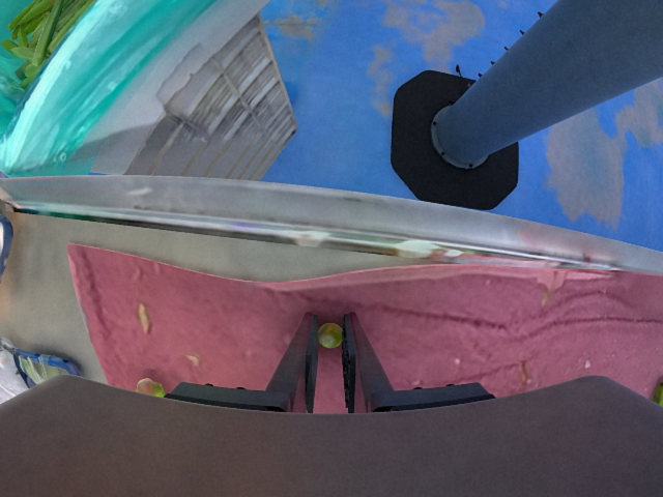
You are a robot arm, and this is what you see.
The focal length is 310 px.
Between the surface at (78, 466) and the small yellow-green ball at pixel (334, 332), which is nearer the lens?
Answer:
the surface at (78, 466)
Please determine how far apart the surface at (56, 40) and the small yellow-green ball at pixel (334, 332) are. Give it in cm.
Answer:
52.0 centimeters
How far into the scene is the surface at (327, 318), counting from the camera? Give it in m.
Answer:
0.146 meters
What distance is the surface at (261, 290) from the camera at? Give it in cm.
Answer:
14.6 centimeters
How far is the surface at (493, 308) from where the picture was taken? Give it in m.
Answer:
0.146 meters
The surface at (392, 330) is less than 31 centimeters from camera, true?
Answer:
yes
